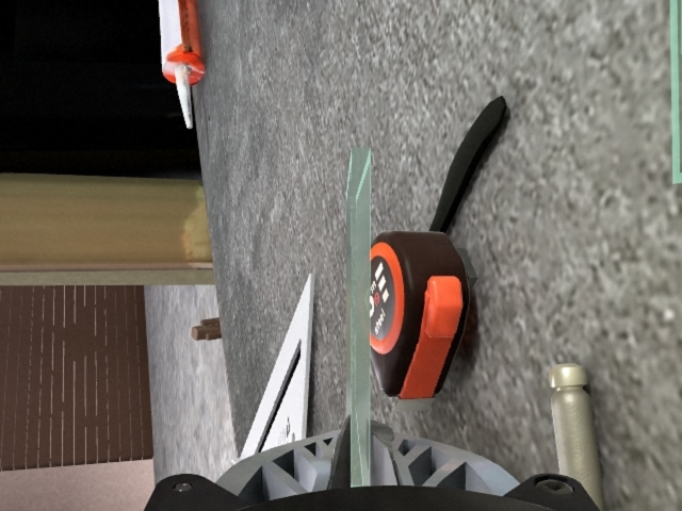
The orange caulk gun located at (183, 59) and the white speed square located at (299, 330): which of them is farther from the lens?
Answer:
It's the orange caulk gun.
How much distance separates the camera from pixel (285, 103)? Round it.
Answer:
Depth: 0.63 meters.
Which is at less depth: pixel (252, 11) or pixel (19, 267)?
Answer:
That would be pixel (252, 11).
